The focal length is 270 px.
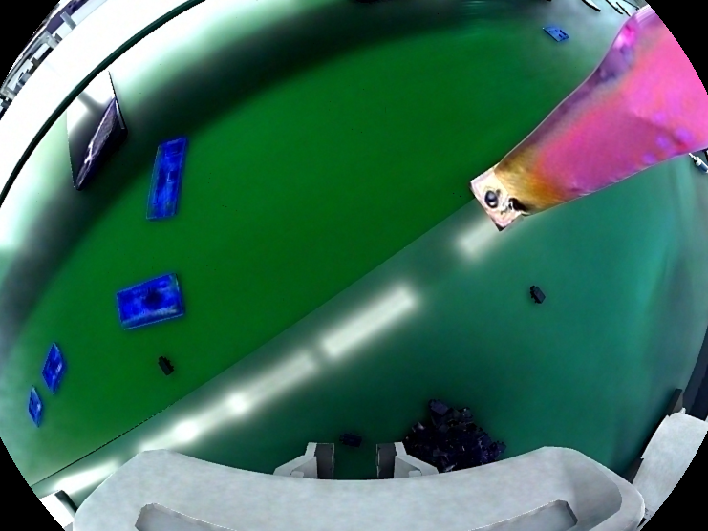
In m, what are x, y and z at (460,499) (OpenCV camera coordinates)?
(0.038, 0.084, 0.066)

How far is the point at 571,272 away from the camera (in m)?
0.17

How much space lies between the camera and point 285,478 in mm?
83

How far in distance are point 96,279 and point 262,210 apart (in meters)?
0.16

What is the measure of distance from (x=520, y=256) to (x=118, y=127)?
0.36 meters

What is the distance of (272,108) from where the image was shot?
0.17 m

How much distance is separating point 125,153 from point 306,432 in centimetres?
27.1

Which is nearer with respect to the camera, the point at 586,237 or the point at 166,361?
the point at 166,361

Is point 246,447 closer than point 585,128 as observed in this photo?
No

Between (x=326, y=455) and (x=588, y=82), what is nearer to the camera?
(x=588, y=82)

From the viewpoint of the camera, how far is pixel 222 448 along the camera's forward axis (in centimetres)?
14.1

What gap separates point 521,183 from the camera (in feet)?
0.48

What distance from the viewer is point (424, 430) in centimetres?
14.4

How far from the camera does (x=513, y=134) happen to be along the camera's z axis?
0.593 feet

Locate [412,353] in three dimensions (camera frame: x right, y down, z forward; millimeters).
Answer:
(35, 53, 155)

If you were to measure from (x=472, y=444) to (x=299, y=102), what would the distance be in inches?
10.73

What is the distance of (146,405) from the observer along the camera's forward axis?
0.14m

